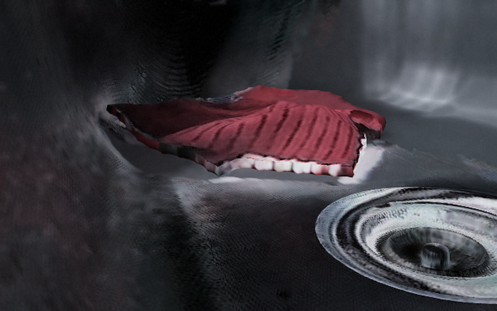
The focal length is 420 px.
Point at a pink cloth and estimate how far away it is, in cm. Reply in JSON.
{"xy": [272, 138], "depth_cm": 25.8}
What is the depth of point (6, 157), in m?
0.104
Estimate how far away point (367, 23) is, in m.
0.373
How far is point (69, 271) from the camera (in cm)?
11.2
